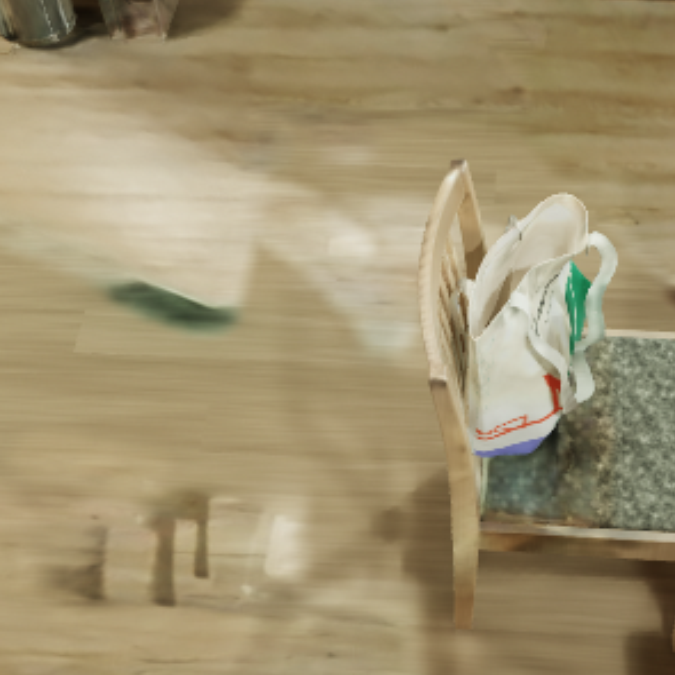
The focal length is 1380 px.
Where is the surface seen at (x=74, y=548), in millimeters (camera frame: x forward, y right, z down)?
(2940, -541, 433)

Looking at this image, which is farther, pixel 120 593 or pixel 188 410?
pixel 188 410

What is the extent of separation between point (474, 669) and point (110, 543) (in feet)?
2.62

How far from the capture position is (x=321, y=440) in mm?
3051

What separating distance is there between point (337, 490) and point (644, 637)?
2.312 feet

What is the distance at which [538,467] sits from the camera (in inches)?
97.14

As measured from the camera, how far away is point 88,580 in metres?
2.89

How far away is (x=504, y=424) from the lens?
241.5 centimetres

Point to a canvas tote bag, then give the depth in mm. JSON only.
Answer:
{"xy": [515, 328], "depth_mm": 2255}

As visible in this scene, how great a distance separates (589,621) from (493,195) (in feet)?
3.83

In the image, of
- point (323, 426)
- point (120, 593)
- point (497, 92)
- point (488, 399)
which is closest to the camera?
point (488, 399)

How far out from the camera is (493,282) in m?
2.40

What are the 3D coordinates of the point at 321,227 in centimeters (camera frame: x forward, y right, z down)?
(343.0, -3.9, -27.2)

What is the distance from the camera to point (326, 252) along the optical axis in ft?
11.09

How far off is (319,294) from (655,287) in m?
0.80

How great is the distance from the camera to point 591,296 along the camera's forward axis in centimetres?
237.7

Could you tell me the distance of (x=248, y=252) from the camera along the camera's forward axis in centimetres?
339.8
